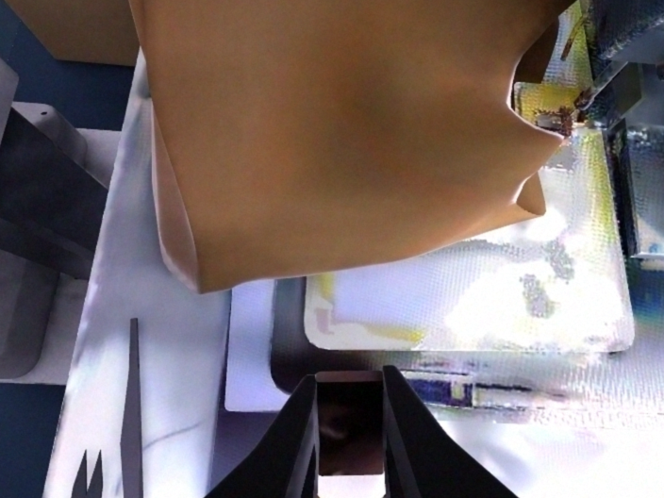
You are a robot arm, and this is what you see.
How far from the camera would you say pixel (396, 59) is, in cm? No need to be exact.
25 centimeters
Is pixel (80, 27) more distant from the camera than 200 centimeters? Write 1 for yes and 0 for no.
0
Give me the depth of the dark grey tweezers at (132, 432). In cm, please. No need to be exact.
30 centimeters
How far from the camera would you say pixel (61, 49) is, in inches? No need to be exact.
50 inches
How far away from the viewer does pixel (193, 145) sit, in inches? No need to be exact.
9 inches
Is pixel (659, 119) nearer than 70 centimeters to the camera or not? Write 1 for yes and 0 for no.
1
